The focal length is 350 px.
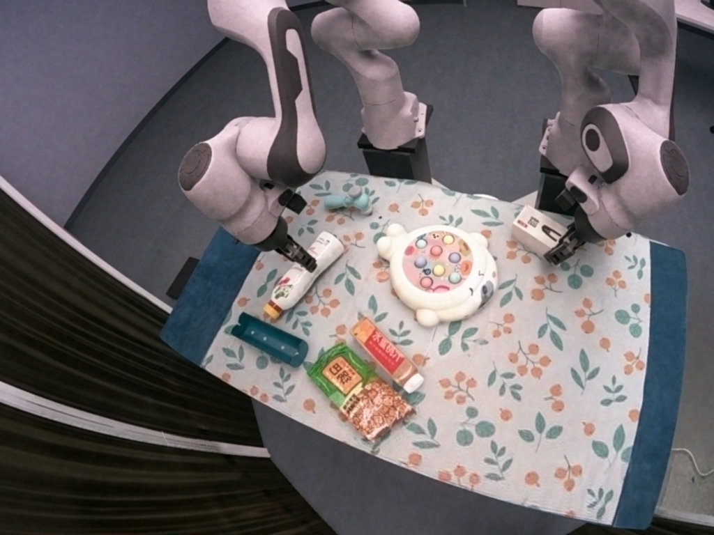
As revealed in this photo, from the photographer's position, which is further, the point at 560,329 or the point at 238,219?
the point at 560,329

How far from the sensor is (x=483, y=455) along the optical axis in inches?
20.43

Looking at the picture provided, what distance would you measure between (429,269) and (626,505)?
598 mm

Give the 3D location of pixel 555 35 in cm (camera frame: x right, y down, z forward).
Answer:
(36.3, -42.6, 47.8)

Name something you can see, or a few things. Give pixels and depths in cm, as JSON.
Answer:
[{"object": "brown drink bottle", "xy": [397, 370], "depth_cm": 59.4}, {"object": "light blue toy mallet", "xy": [336, 203], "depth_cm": 84.2}, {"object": "white drink bottle", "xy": [298, 274], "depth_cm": 73.1}, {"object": "dark teal case", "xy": [245, 319], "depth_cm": 75.8}]

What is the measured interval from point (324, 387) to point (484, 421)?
29.9cm

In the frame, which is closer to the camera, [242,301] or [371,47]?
[371,47]

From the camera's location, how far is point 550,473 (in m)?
0.47

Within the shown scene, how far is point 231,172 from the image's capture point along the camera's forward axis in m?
0.46

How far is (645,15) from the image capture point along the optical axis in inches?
9.34

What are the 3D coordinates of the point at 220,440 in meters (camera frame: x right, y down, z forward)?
(-0.470, 0.598, 1.058)

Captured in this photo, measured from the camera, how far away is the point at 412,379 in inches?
23.02

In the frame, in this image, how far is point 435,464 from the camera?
53.3 centimetres

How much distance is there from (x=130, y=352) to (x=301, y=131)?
2.679 feet

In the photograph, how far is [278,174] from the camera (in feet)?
1.50

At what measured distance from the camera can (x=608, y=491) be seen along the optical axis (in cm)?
41.2

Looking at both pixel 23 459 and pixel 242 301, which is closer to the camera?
pixel 23 459

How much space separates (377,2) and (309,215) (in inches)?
21.03
